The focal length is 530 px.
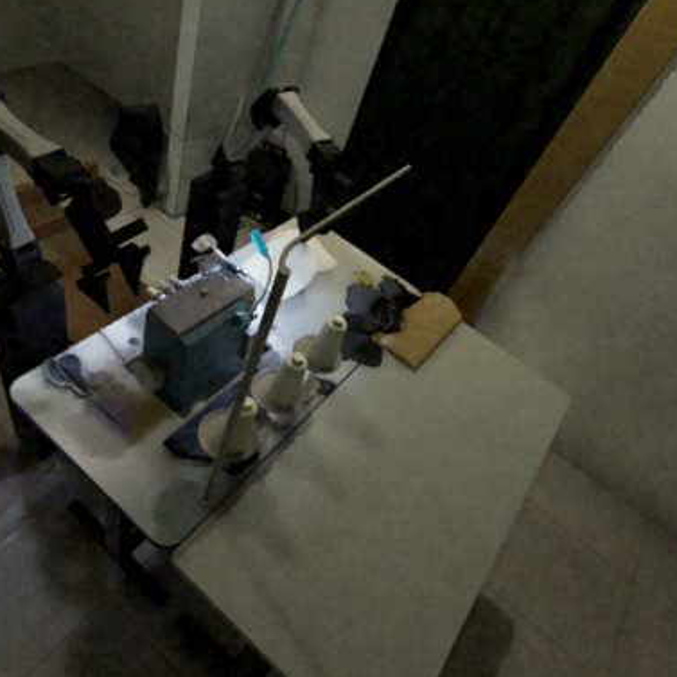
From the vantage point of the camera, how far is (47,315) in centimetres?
125.0

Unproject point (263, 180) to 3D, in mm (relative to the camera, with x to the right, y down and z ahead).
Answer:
(-396, -799, 2690)

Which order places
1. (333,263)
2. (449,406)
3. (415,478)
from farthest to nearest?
(333,263) > (449,406) > (415,478)

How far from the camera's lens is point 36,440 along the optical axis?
1.570 meters

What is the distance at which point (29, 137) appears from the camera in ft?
2.911

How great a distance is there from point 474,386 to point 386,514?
506 millimetres

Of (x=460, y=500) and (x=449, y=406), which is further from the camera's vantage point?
(x=449, y=406)

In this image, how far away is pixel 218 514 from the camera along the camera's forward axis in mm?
1008

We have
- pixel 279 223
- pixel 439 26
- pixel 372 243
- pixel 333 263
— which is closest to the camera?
pixel 333 263

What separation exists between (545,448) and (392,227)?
1.268m

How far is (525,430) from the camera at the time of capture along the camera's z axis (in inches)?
57.20

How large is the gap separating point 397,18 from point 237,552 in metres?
1.907

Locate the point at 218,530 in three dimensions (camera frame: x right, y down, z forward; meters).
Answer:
(-0.235, 0.377, 0.988)

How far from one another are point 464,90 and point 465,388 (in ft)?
3.713

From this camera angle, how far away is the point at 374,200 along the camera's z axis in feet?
7.792

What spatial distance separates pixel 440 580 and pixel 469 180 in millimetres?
1553

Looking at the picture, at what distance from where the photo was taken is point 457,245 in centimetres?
227.6

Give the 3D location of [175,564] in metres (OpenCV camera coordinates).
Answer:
(-0.302, 0.420, 0.924)

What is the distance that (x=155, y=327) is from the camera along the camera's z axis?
1028mm

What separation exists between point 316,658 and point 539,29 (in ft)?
6.139

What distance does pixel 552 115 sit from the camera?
1.891m

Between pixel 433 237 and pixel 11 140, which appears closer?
pixel 11 140

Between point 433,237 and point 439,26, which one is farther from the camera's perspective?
point 433,237
